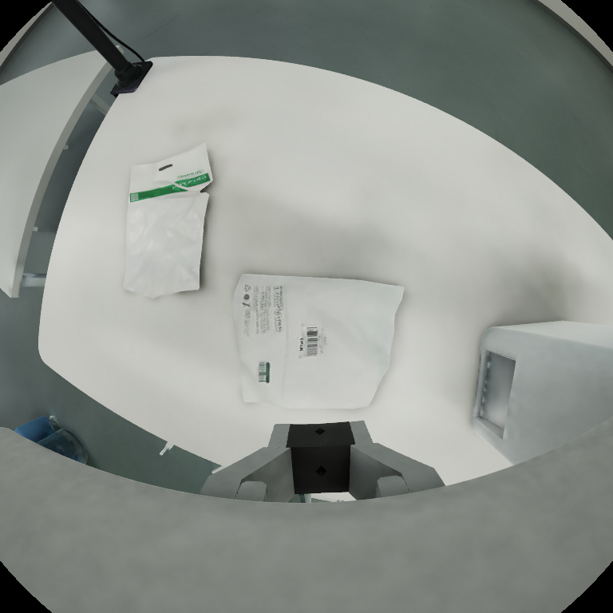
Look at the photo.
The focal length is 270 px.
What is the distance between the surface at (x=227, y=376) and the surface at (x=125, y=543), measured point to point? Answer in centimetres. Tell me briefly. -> ~32.0 centimetres
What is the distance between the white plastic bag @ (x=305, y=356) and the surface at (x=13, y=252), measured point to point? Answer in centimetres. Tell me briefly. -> ~62.8 centimetres
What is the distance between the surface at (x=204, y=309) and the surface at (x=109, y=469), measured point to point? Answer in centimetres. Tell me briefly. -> ~166.2 centimetres
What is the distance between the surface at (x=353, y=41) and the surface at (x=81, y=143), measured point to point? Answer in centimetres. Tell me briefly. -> ~168.4 centimetres
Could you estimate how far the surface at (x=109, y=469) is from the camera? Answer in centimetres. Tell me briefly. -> The depth is 114.6 centimetres.
